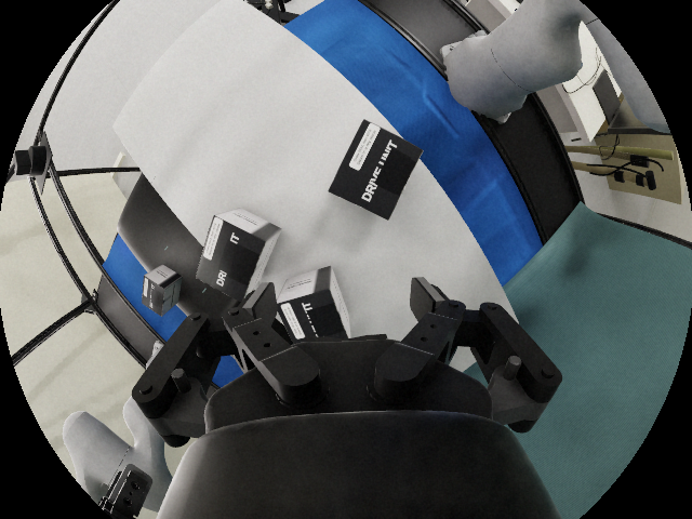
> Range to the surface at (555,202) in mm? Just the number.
404
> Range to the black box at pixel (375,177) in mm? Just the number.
156
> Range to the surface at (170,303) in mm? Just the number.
320
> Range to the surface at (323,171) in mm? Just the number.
204
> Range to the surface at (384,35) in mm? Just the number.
294
